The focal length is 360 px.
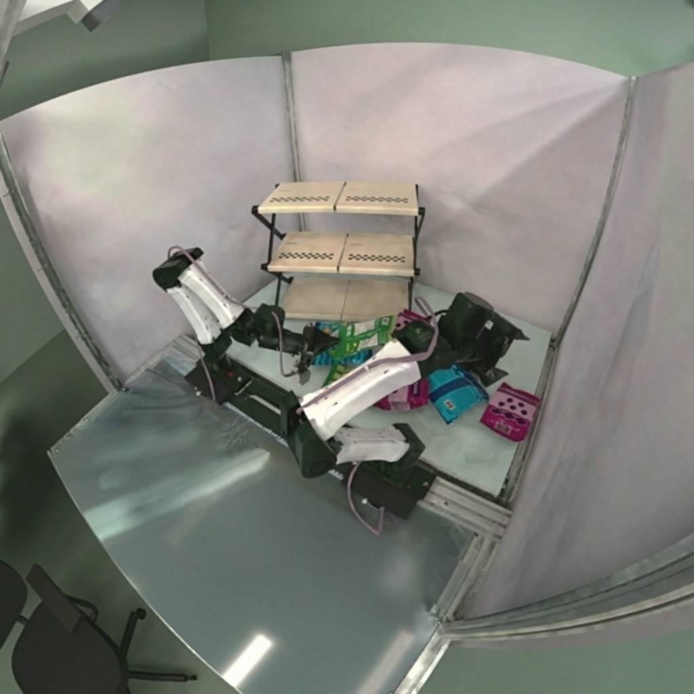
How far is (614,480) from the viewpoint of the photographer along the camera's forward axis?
0.28 meters

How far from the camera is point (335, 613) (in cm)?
59.4

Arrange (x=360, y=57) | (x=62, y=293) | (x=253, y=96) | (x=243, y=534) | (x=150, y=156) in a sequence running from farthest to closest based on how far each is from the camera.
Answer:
(x=253, y=96), (x=360, y=57), (x=150, y=156), (x=62, y=293), (x=243, y=534)

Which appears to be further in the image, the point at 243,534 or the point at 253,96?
the point at 253,96

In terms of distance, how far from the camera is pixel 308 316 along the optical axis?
4.162 feet

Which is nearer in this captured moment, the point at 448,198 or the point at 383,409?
the point at 383,409

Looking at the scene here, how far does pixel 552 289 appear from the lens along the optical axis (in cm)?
110.8

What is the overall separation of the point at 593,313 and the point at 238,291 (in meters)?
1.28

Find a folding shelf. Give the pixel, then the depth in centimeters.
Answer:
(360,304), 129.5 centimeters

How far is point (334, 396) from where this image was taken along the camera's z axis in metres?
0.52

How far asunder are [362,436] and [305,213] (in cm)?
123.4

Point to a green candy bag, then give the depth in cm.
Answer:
(356,341), 93.3 cm

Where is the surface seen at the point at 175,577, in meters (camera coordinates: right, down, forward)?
(-0.395, 0.529, 0.639)

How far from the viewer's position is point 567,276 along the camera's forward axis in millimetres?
1044

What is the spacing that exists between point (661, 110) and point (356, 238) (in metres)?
1.03

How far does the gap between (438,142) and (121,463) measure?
4.608 ft

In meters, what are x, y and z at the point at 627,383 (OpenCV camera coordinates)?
(0.347, 0.046, 0.346)

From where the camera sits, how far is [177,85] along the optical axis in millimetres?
832

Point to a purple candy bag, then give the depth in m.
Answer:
(512, 409), 0.881 m

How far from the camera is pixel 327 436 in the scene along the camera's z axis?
0.53m
